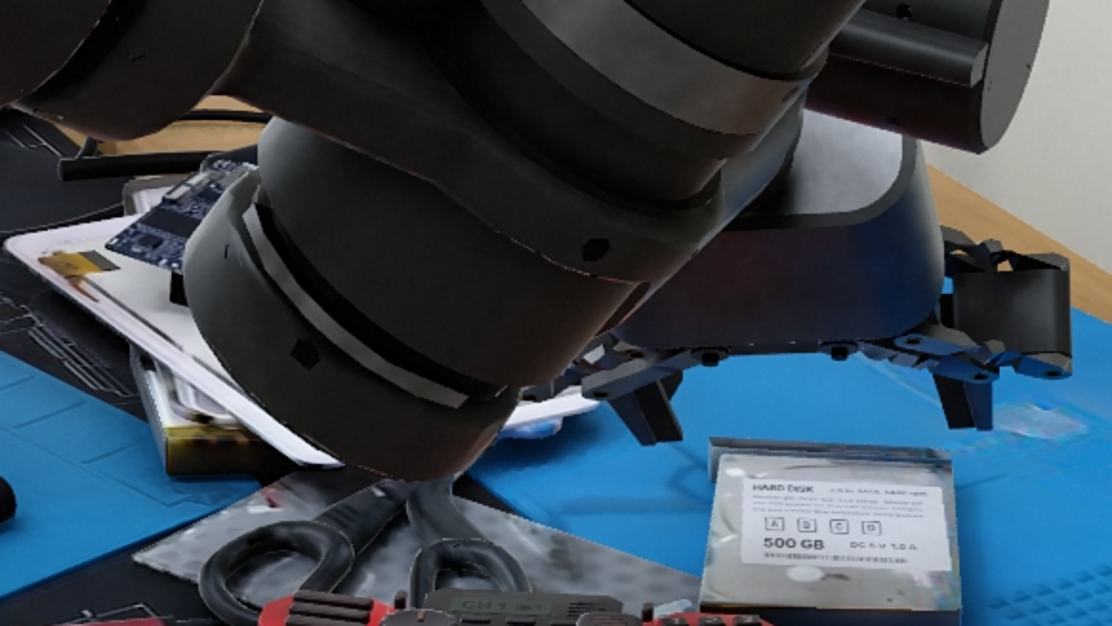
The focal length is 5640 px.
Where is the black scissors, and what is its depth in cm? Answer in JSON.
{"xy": [332, 552], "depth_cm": 161.8}
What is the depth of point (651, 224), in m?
0.98
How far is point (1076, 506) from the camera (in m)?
1.68
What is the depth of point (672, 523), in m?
1.66
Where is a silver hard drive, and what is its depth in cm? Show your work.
Position in the image: (874, 552)
Opposite edges: (709, 534), (957, 547)
Size in the image = √((957 − 709)² + (547 − 534)²) = 248 px
True size ≈ 7.1 cm
Distance = focal length × true size ÷ size in the image = 5640 × 7.1 ÷ 248 = 161.5 cm
